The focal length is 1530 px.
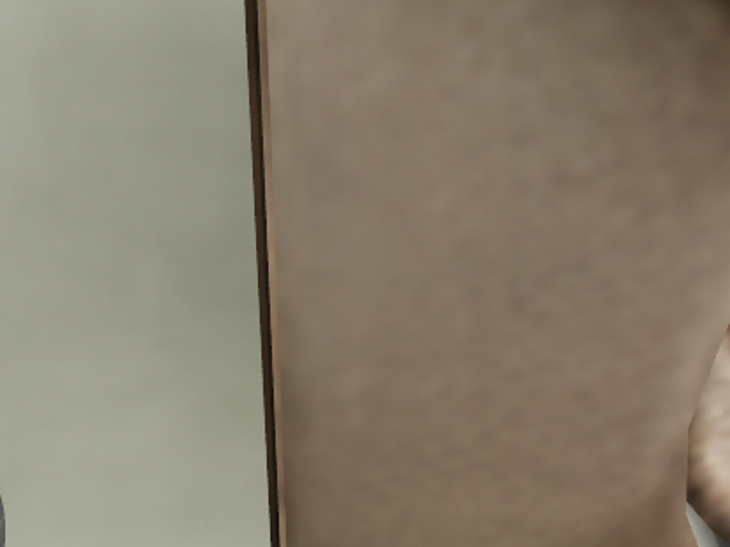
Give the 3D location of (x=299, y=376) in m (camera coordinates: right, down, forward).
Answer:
(-0.006, 0.009, 0.133)

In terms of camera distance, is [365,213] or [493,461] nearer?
[365,213]

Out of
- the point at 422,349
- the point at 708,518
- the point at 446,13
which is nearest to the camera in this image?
the point at 446,13

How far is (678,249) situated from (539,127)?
0.062 feet

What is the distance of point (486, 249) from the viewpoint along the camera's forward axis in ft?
0.413

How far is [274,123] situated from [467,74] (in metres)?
0.015

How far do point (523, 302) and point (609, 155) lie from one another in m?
0.016

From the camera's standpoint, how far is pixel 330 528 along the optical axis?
0.145m

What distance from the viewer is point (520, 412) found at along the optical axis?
0.139 m

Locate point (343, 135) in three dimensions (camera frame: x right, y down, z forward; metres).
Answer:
(-0.002, -0.010, 0.117)

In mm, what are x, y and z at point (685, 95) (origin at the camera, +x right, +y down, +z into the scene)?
(25, -14, 119)

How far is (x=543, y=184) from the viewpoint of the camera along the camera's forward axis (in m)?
0.123

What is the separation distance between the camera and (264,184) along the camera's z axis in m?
0.121

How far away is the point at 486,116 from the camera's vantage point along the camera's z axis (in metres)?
0.118

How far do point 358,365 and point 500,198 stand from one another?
0.067 ft

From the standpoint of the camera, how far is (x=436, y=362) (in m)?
0.133

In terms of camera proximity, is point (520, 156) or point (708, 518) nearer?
point (520, 156)

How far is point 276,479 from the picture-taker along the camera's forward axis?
0.143 metres

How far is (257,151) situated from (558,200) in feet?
0.081

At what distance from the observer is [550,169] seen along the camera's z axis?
0.399 ft

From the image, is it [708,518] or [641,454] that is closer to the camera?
[641,454]

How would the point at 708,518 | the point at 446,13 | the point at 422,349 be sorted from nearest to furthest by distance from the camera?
the point at 446,13
the point at 422,349
the point at 708,518

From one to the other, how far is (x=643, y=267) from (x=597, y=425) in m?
0.019
